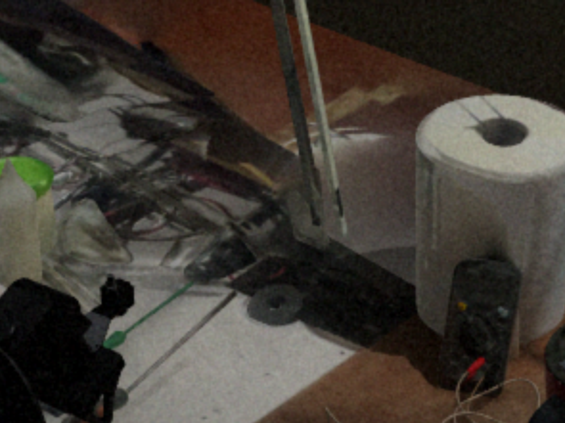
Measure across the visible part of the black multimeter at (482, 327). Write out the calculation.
Actual size ≈ 7.2 cm
Endpoints: (444, 321), (512, 332)
Apparent size = √((512 - 444)² + (332 - 321)²) = 69 px
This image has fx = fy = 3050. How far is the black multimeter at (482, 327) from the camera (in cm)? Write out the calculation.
Depth = focal length × actual size / apparent size = 3050 × 7.2 / 69 = 318.3 cm
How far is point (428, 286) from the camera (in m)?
3.246
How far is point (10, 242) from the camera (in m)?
3.360
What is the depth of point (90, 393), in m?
2.977
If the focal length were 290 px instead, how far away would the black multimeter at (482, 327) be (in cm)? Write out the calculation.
Depth = focal length × actual size / apparent size = 290 × 7.2 / 69 = 30.3 cm
